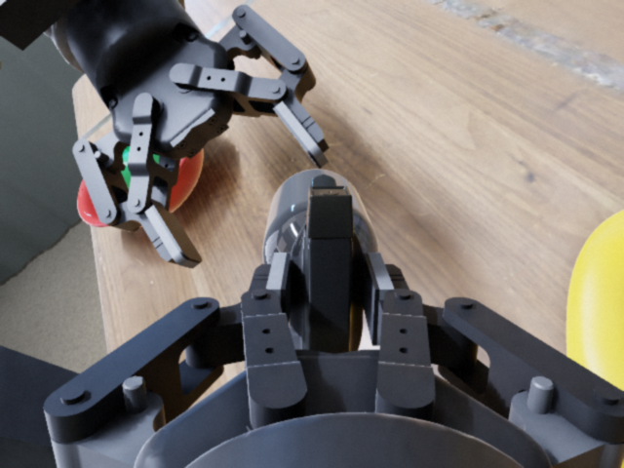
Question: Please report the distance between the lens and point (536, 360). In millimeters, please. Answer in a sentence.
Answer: From the lens, point (536, 360) is about 122 millimetres away.

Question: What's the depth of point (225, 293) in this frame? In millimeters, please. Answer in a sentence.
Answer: From where the picture was taken, point (225, 293) is about 419 millimetres away.

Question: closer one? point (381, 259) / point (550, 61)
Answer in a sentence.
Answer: Of point (381, 259) and point (550, 61), nearest the camera position is point (381, 259).

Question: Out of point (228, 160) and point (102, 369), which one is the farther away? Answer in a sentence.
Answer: Out of point (228, 160) and point (102, 369), the one further from the camera is point (228, 160).

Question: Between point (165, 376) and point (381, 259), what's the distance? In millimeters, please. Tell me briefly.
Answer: Straight-line distance, point (165, 376) to point (381, 259): 93 millimetres.

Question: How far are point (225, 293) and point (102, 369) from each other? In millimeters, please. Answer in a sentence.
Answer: The estimated distance from point (102, 369) to point (225, 293) is 302 millimetres.

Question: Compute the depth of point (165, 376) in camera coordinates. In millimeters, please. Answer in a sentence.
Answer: The camera is separated from point (165, 376) by 128 millimetres.

